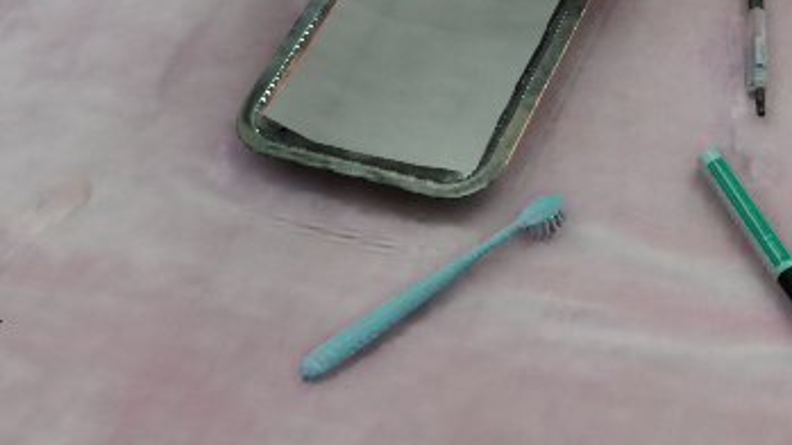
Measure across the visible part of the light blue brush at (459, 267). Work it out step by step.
True size: about 18.0 cm
Endpoints: (299, 365), (562, 205)
Size in the image = sqrt((562 - 299)^2 + (365 - 205)^2) = 308 px
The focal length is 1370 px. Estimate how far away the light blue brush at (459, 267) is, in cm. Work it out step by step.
Depth = focal length * true size / size in the image = 1370 * 18.0 / 308 = 80.1 cm
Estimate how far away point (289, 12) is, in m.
0.961
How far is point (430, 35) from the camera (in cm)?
92.6
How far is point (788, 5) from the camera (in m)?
0.918
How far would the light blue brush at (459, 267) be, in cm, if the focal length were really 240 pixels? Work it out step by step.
Depth = focal length * true size / size in the image = 240 * 18.0 / 308 = 14.0 cm
